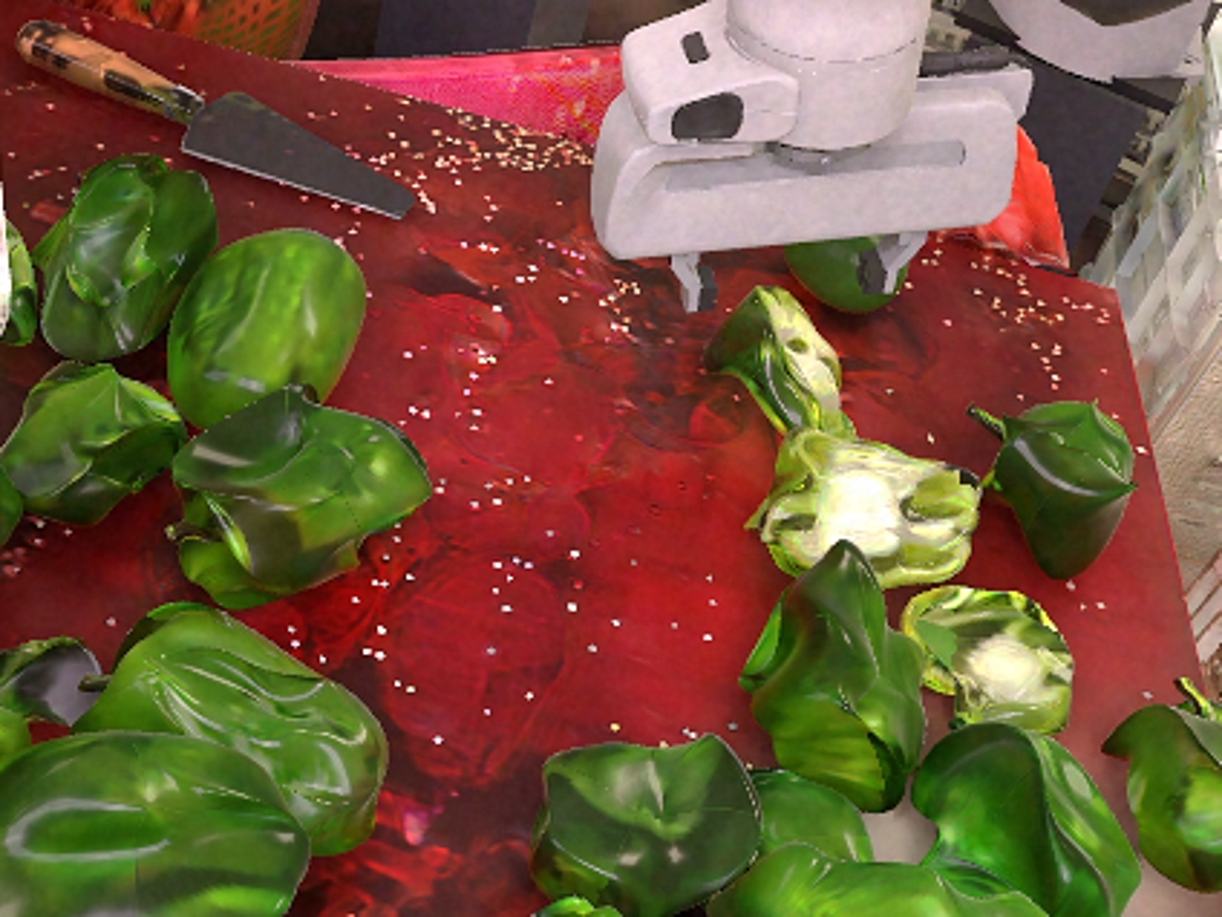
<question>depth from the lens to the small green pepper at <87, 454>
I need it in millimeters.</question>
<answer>745 millimeters</answer>
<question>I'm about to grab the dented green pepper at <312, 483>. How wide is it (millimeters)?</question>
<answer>111 millimeters</answer>
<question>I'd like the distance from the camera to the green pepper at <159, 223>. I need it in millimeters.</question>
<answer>852 millimeters</answer>
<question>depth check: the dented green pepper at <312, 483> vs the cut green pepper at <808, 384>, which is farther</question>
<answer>the cut green pepper</answer>
